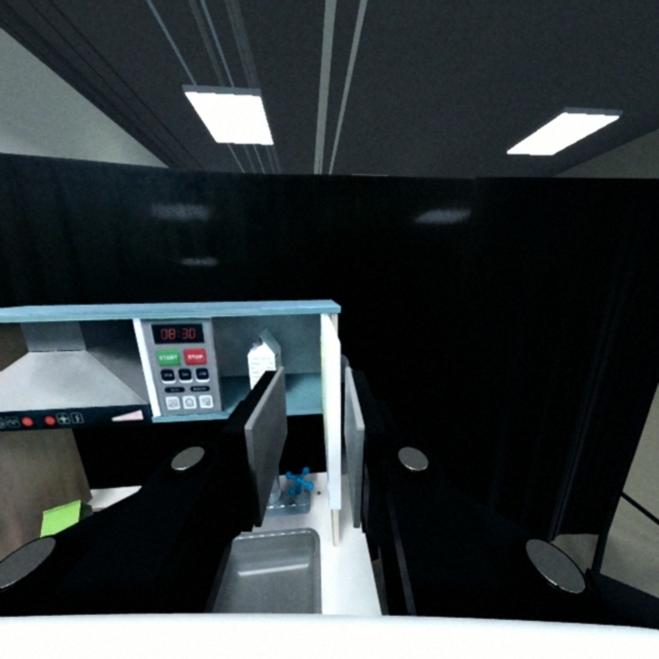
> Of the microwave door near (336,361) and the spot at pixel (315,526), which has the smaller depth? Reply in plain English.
From the camera's viewpoint, the closer of the microwave door near (336,361) and the spot at pixel (315,526) is the microwave door near (336,361).
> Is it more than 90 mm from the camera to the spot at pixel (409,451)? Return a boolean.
false
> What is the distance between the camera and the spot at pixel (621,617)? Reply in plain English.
Looking through the camera, the spot at pixel (621,617) is about 29 mm away.
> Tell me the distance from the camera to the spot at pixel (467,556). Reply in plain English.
The image puts the spot at pixel (467,556) at a depth of 30 mm.
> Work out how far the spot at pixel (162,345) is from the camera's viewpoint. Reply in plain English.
The spot at pixel (162,345) sits 254 mm from the camera.
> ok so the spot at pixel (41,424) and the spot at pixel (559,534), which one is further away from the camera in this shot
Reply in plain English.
For the spot at pixel (41,424) versus the spot at pixel (559,534), the deeper object is the spot at pixel (559,534).
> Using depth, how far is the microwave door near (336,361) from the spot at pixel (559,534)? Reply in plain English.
The microwave door near (336,361) and the spot at pixel (559,534) sit about 1747 mm from each other.
